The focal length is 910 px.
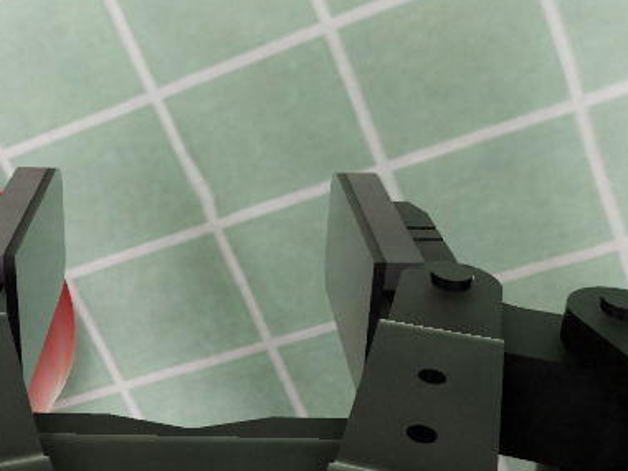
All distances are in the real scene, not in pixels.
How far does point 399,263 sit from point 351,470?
5.5cm

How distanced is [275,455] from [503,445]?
42 mm

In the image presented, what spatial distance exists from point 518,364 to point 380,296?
0.066 ft

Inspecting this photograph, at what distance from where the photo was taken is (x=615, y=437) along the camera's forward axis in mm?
111

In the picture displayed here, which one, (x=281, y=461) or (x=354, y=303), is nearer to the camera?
(x=281, y=461)

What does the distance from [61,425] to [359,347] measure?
54mm

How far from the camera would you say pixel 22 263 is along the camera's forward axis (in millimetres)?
119

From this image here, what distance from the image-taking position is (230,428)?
0.087 metres

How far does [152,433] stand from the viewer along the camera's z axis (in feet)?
0.278

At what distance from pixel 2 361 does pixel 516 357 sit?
59mm

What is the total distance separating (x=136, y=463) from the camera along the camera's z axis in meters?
0.079

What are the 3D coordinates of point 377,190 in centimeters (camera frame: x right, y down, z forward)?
(1.0, -0.7, 14.4)

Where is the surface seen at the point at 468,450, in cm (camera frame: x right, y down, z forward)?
(1.2, 1.7, 7.5)

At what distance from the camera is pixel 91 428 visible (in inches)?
3.33

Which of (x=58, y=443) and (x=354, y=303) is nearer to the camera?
(x=58, y=443)

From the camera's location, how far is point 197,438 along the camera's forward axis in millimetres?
84

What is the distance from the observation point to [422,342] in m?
0.090

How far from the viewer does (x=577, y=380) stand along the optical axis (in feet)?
0.358

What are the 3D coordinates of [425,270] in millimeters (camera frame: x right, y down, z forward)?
(14, 4, 117)

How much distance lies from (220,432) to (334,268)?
67 mm
